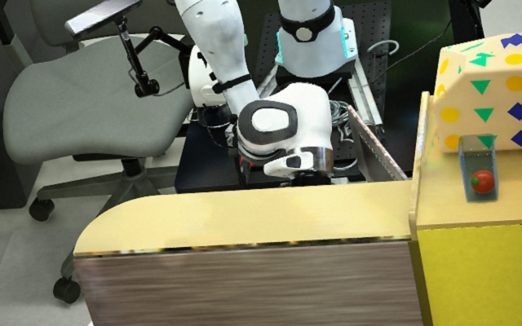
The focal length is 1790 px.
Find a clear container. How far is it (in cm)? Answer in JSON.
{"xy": [477, 160], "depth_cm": 304.3}
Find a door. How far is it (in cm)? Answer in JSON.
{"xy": [366, 137], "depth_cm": 340.5}
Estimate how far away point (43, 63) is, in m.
4.707
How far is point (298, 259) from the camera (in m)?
3.165
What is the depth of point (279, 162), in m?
3.291
